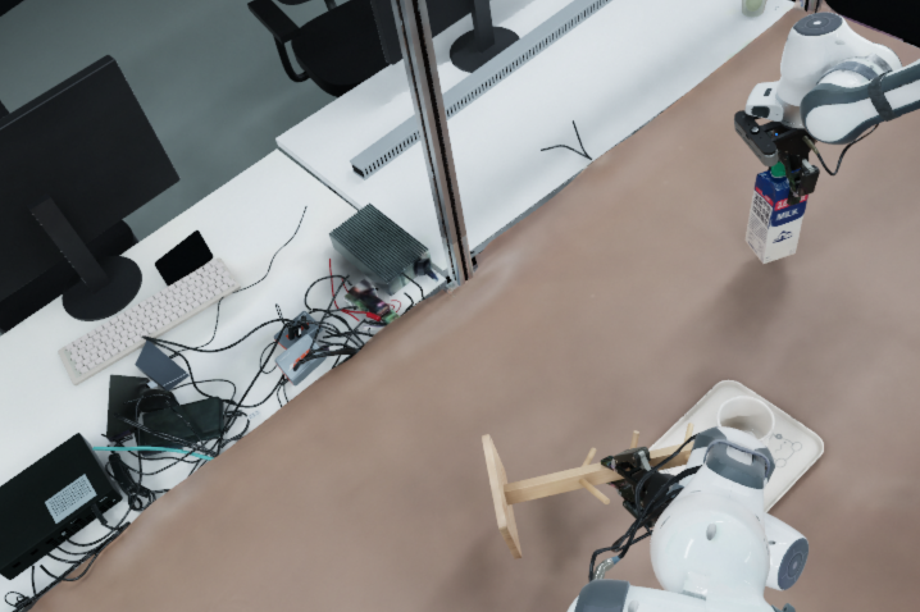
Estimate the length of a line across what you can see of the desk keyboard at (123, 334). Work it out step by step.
True size ≈ 42.9 cm
Endpoints: (65, 369), (230, 272)
Apparent size = sqrt((230 - 65)^2 + (369 - 272)^2) = 191 px
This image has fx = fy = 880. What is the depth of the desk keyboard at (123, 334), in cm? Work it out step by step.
Distance from the camera = focal length * true size / apparent size = 880 * 42.9 / 191 = 197.7 cm
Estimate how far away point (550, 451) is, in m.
1.640
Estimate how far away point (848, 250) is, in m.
1.793
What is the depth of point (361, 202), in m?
2.149
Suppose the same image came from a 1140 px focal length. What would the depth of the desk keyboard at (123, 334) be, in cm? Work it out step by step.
Distance from the camera = focal length * true size / apparent size = 1140 * 42.9 / 191 = 256.1 cm
